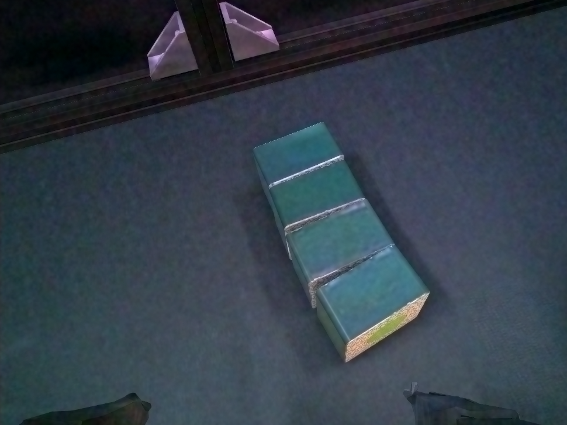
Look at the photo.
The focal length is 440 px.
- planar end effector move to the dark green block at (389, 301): Right 0.038 m; up 0.007 m.
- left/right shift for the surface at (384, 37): Right 0.058 m.
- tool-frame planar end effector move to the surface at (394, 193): Right 0.054 m; up 0.038 m.
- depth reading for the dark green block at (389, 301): 0.156 m.
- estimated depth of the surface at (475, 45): 0.281 m.
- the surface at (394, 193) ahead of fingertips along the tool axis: 0.117 m.
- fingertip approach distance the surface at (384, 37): 0.168 m.
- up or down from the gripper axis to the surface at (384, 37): Up.
